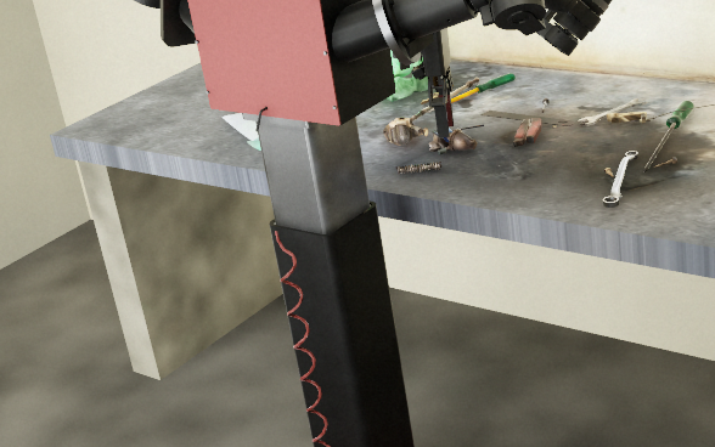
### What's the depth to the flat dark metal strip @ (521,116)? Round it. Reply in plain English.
2.8 m from the camera.

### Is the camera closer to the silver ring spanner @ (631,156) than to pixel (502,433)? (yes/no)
yes

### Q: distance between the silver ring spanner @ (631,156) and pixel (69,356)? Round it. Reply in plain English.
Somewhere around 1.9 m.

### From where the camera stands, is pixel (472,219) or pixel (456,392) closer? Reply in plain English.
Pixel (472,219) is closer.

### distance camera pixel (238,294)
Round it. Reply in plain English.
About 3.7 m.

